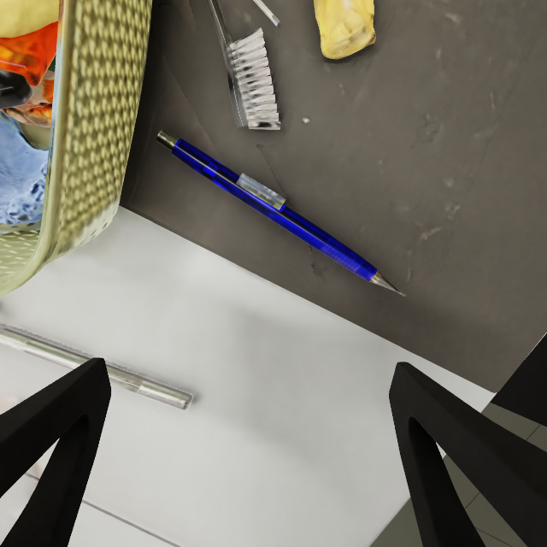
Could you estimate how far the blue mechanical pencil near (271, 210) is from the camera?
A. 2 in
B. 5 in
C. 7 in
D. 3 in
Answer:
C
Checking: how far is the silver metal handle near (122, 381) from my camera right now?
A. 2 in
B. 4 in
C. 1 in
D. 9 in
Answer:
D
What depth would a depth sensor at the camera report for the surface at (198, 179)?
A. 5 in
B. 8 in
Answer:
B
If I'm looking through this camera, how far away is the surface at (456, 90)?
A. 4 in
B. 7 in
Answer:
B
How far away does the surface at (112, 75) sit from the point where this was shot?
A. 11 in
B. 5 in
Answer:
B
